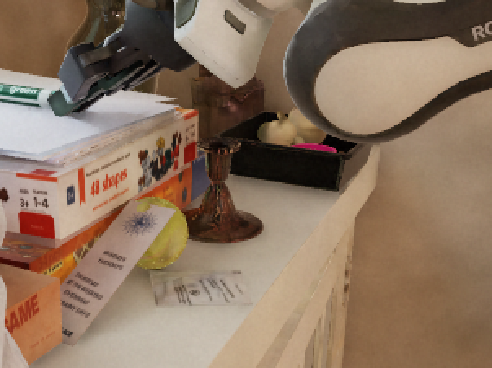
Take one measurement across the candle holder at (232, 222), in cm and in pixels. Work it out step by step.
True size: about 10.9 cm
Opposite edges: (206, 137), (227, 242)
Apparent size = sqrt((227 - 206)^2 + (242 - 137)^2) = 107 px
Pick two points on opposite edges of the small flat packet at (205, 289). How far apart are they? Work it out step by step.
True size: about 7.8 cm
Opposite edges: (153, 289), (247, 289)
Apparent size = 247 - 153 = 94 px
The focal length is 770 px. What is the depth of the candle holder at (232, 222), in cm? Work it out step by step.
Depth = focal length * true size / apparent size = 770 * 10.9 / 107 = 78.4 cm
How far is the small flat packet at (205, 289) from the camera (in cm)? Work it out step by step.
Depth = focal length * true size / apparent size = 770 * 7.8 / 94 = 63.9 cm
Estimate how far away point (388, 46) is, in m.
0.462
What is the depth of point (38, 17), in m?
1.063
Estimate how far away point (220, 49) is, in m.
0.533
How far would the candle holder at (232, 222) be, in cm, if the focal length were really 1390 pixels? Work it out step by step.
Depth = focal length * true size / apparent size = 1390 * 10.9 / 107 = 141.6 cm
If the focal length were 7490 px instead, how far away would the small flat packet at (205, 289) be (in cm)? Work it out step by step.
Depth = focal length * true size / apparent size = 7490 * 7.8 / 94 = 621.5 cm
